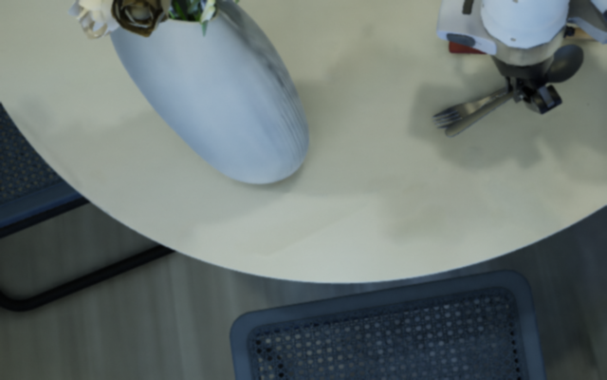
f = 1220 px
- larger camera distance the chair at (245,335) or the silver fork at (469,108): The chair
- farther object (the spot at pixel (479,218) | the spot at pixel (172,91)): The spot at pixel (479,218)
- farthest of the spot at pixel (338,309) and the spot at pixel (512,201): The spot at pixel (338,309)
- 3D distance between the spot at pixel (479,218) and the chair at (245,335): 0.5 m
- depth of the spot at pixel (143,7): 1.0 m
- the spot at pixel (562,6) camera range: 1.2 m
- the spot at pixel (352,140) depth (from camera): 1.5 m
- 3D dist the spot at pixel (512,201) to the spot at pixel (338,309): 0.4 m
